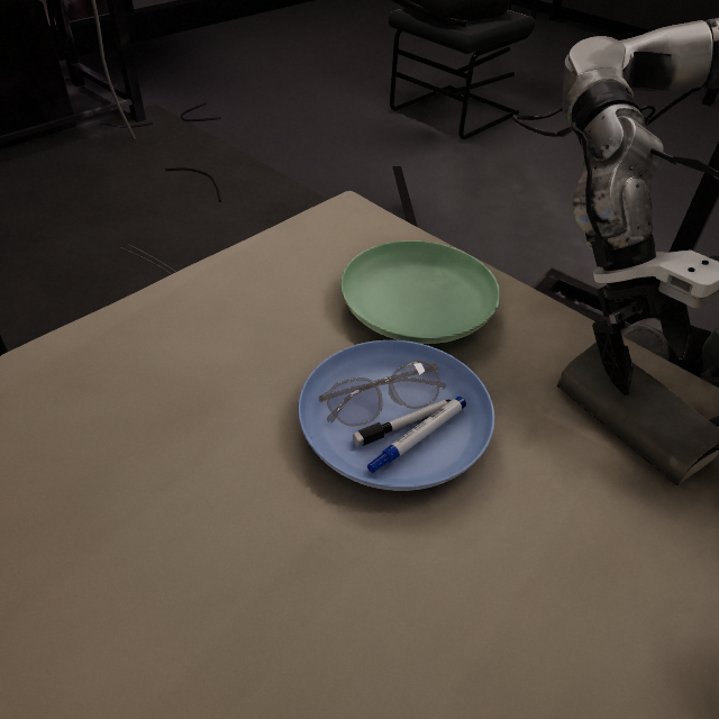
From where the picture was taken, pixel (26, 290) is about 1.997m away.
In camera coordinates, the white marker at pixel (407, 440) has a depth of 0.598m.
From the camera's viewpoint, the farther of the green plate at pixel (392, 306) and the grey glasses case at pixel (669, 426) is the green plate.
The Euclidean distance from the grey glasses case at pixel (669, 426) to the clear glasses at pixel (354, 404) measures 0.300m.
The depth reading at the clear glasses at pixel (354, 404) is 0.628m.
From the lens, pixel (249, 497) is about 0.569m away.
